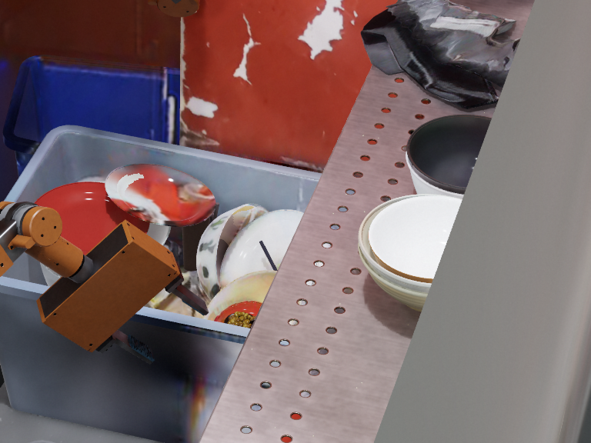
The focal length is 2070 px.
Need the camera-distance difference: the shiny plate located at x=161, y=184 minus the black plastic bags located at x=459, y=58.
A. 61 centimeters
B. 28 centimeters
A
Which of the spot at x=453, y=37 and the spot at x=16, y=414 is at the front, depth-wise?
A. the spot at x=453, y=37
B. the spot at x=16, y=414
A
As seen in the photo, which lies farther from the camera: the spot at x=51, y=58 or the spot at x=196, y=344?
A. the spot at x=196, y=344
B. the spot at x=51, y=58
B
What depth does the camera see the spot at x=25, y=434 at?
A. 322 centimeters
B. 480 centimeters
A
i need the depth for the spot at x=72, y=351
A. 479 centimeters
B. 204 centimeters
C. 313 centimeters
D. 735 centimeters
C
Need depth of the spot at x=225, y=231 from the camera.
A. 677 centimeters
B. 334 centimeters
B
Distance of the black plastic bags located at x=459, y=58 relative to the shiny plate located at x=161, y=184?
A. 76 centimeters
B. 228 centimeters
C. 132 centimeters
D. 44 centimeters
A
